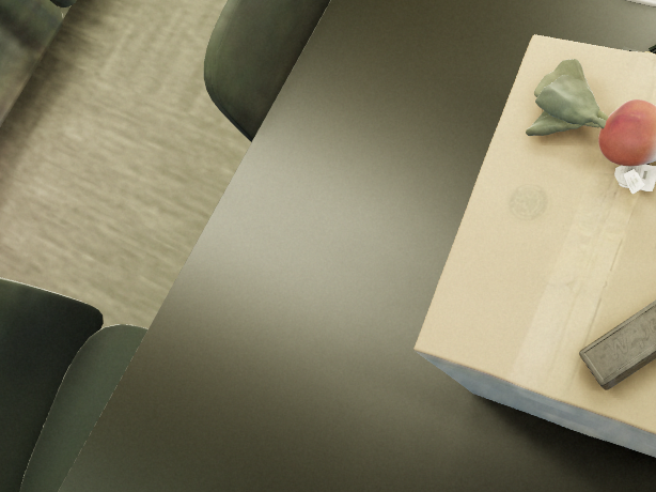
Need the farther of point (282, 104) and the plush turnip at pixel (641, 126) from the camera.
point (282, 104)
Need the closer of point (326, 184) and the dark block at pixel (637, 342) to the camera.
dark block at pixel (637, 342)
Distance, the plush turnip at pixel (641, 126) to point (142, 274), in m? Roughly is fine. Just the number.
1.8
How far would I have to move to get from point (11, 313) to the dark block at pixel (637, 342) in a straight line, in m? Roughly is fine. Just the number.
1.3
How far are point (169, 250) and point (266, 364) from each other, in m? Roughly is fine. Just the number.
1.1
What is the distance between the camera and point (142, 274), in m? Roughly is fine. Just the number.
2.8
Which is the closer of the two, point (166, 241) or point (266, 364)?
point (266, 364)
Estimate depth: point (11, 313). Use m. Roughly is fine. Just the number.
2.1
